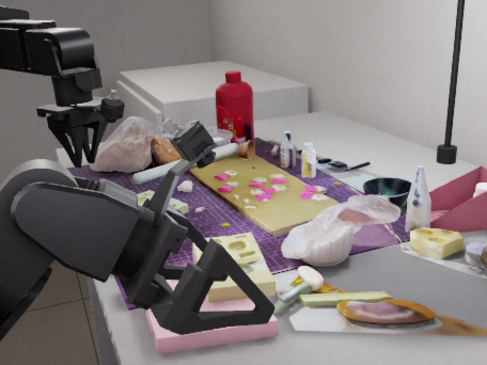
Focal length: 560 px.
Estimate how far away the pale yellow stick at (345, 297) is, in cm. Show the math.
Actual span: about 10.4 cm
Edge pixels: (299, 300), (390, 296)
Span in the image = sqrt((390 - 299)^2 + (300 - 296)^2) = 91 px
Depth = focal length * actual span / span in the image = 560 * 10.4 / 91 = 64.0 cm
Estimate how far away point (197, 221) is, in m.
0.890
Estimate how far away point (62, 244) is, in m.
0.382
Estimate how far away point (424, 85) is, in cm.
121.1
